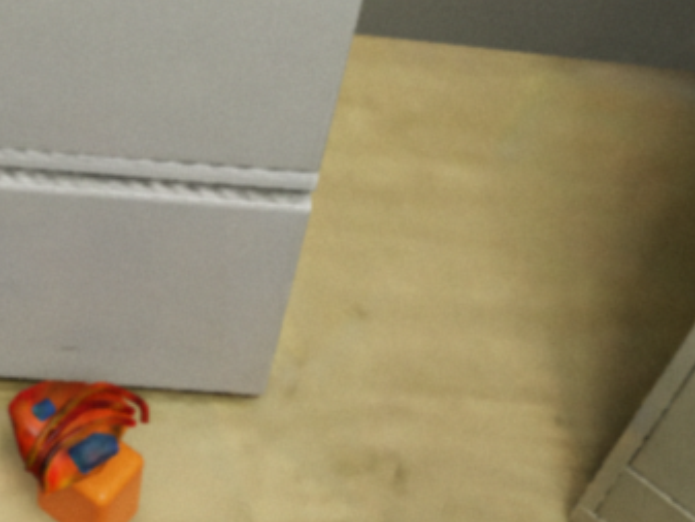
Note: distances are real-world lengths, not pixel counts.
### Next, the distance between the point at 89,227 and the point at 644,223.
25.6in

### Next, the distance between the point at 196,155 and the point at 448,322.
18.0in

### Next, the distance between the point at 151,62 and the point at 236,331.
12.4in

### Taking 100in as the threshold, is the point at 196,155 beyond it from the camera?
no

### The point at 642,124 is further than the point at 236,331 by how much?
15.7in

